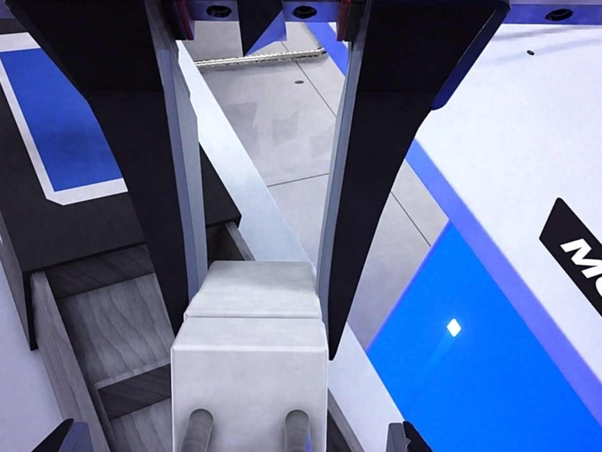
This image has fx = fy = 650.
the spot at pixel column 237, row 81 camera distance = 60.3 inches
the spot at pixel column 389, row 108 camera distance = 5.3 inches
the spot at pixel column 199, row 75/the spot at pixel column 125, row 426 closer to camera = the spot at pixel column 125, row 426
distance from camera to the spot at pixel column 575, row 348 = 11.4 inches
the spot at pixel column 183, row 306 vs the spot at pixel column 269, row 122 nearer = the spot at pixel column 183, row 306
